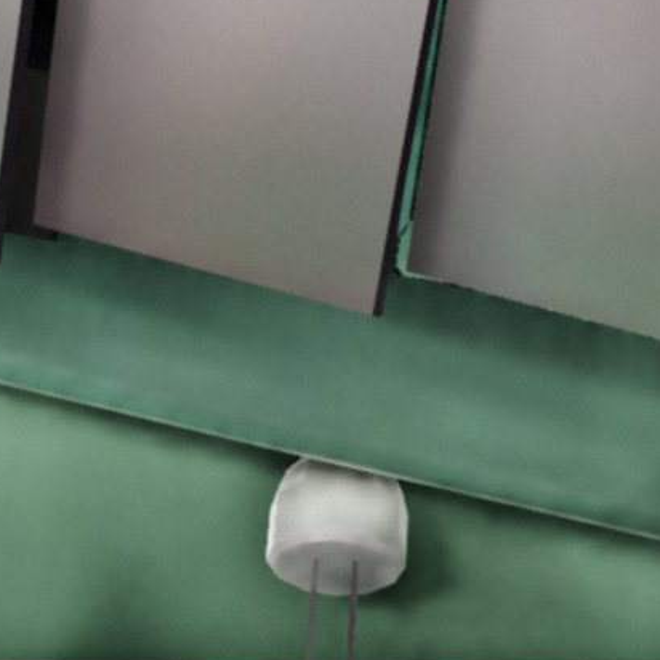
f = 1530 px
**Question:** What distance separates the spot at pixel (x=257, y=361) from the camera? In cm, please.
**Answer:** 12.9 cm

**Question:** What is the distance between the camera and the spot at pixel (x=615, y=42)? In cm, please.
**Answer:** 8.5 cm

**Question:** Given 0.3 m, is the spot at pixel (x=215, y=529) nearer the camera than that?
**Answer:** yes

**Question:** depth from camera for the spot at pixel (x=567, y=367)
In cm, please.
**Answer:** 12.9 cm

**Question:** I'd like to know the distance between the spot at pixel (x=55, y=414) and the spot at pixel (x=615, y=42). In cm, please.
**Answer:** 8.1 cm

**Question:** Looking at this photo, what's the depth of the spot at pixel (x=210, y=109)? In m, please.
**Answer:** 0.086 m

